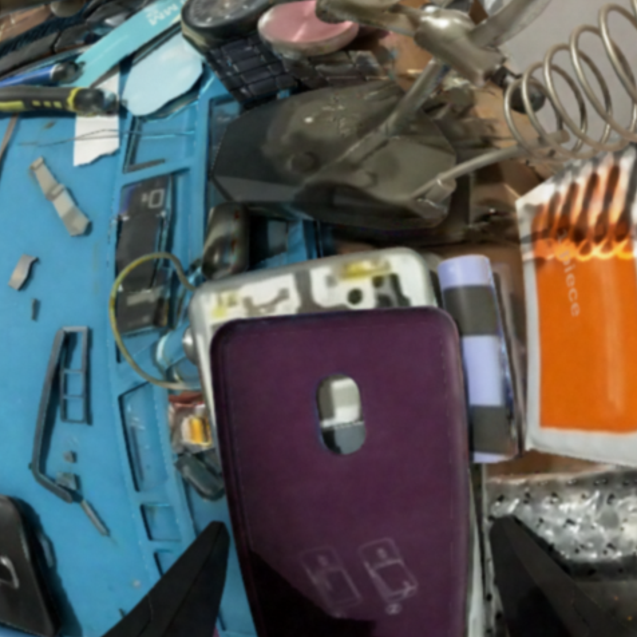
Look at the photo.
distance the small gray block at [193, 471] and the purple phone back cover at [367, 522]
Tell me briefly.
roughly 6.0cm
distance the spot at pixel [292, 115] and the spot at pixel [353, 582]
Tell me briefly.
roughly 16.3cm
distance the spot at pixel [134, 379] and the spot at pixel [268, 447]
Tell me briefly.
roughly 5.8cm
distance the spot at pixel [225, 411] and the spot at pixel [596, 578]
Tell me briefly.
roughly 12.6cm
